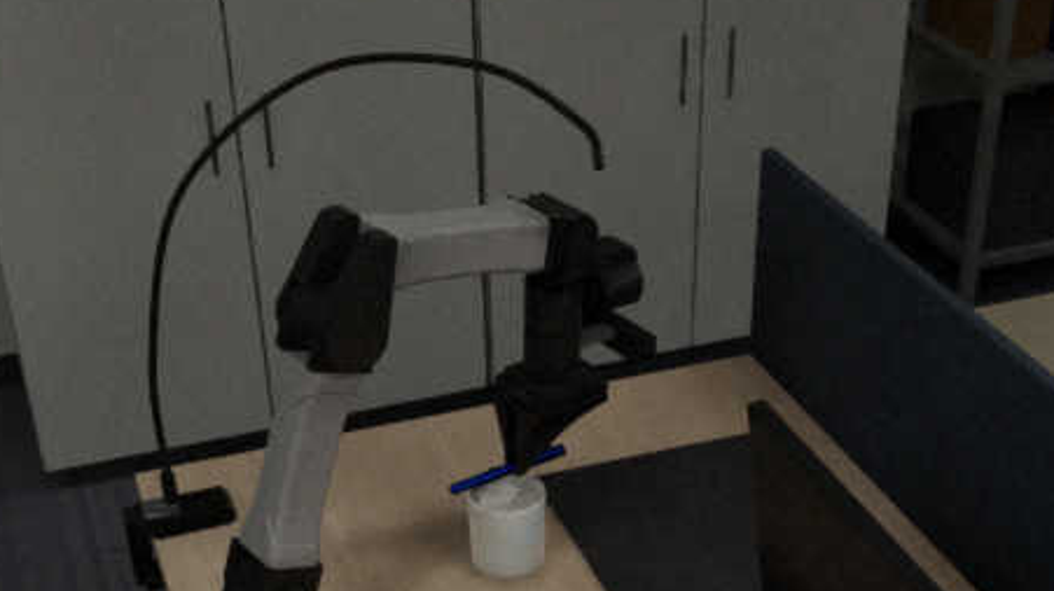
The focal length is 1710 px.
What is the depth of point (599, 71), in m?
3.25
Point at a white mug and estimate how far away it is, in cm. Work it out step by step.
Position in the image: (496, 536)
Endpoints: (469, 526), (543, 526)
Span in pixels = 543 - 469 = 74 px
Real span ≈ 7.8 cm
Depth = focal length · real span / span in pixels = 1710 · 7.8 / 74 = 180.2 cm
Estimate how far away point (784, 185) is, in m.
2.03
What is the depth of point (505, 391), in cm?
171.1
